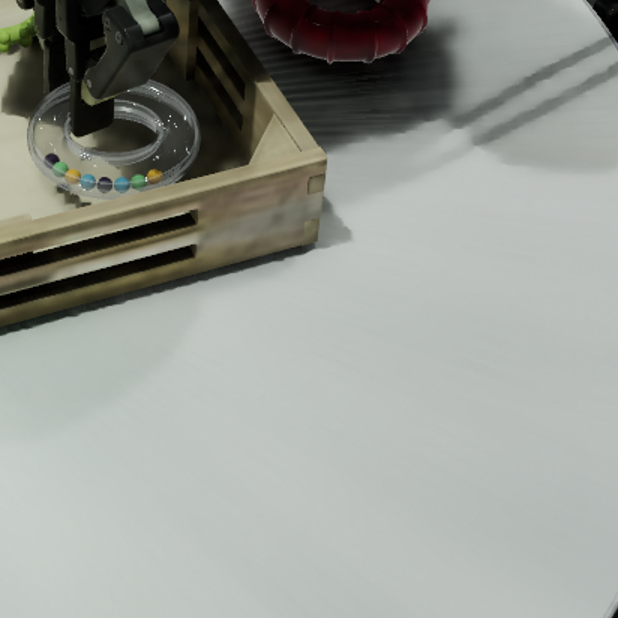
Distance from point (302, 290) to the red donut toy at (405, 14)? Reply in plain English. They're about 19.0 cm apart.
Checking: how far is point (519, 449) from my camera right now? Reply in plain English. Approximately 70.6 cm.
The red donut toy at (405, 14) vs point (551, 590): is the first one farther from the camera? yes
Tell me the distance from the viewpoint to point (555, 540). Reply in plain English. 67.7 cm, roughly.
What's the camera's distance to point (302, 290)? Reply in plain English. The camera is 75.6 cm from point (302, 290).
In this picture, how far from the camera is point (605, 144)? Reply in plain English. It's 84.4 cm away.
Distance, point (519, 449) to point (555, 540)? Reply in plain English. Best guess: 4.5 cm.
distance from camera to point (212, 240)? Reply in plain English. Approximately 74.1 cm.
